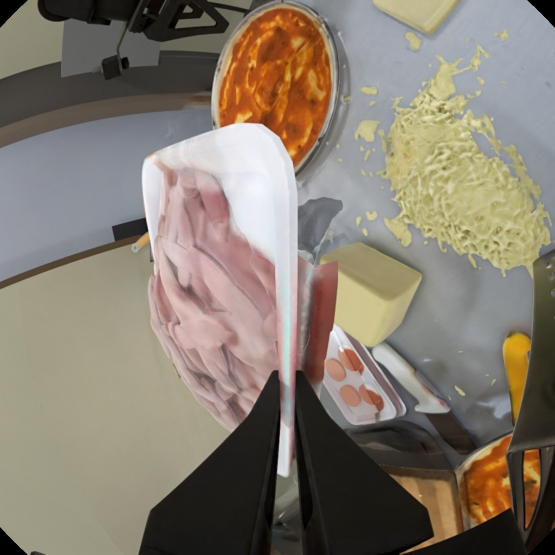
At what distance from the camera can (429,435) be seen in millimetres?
288

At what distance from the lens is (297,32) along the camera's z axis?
25.2cm

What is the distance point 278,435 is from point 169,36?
1.044ft

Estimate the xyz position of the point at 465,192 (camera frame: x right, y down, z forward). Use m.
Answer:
(0.162, -0.073, 0.172)

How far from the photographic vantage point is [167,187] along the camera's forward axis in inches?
5.09

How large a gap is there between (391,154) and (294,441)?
28.2cm

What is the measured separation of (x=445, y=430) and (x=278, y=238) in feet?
1.226

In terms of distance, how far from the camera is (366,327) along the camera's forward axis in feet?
0.840

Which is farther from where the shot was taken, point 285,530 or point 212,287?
point 285,530

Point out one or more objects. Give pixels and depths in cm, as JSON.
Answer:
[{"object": "pale yellow cheese block", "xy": [377, 279], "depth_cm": 24.4}, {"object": "white handled knife", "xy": [414, 377], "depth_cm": 28.8}]

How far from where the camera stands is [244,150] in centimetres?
6.7

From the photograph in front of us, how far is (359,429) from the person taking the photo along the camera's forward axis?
0.408 meters

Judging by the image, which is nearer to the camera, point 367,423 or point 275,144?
point 275,144

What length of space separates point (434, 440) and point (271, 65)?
0.637 meters

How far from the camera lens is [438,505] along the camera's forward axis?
0.153 meters

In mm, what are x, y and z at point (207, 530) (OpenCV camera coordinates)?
(-11, 41, 26)

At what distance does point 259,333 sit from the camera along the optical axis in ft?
0.345

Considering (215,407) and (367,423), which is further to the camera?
(367,423)
